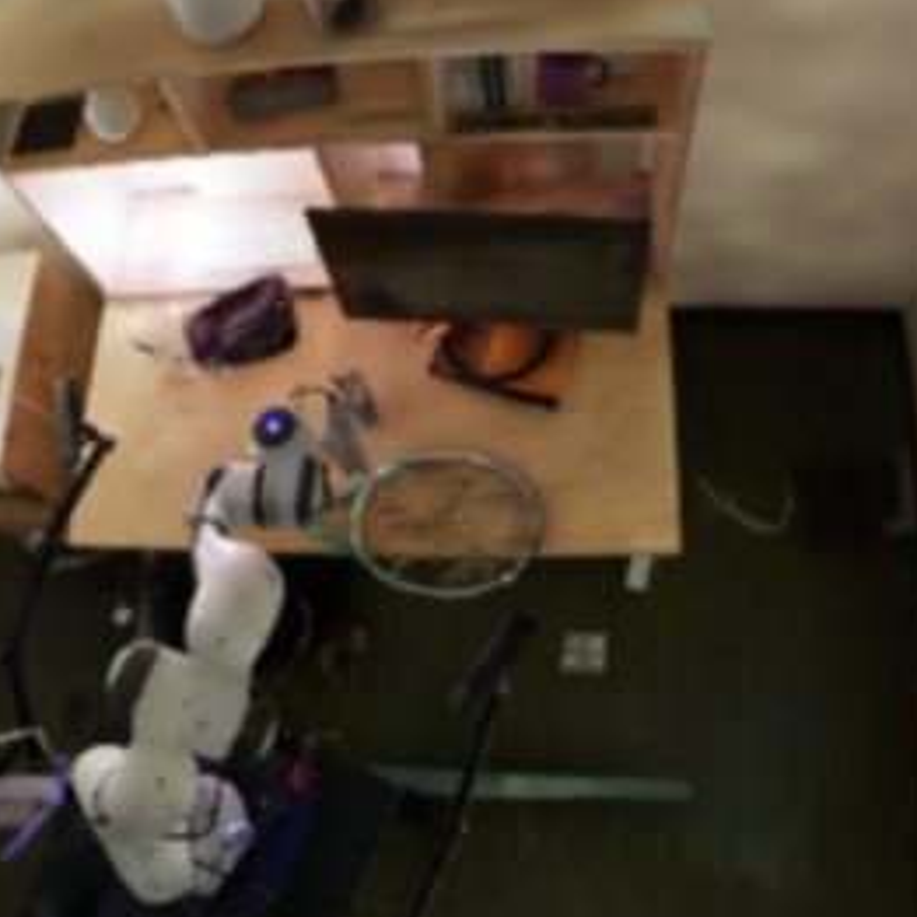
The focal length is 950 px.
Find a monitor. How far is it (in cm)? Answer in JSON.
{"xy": [526, 271], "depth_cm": 153.7}
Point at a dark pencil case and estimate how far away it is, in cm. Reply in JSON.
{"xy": [211, 337], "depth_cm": 187.7}
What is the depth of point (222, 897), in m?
1.535
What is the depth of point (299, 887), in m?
1.549
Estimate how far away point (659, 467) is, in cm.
176.8
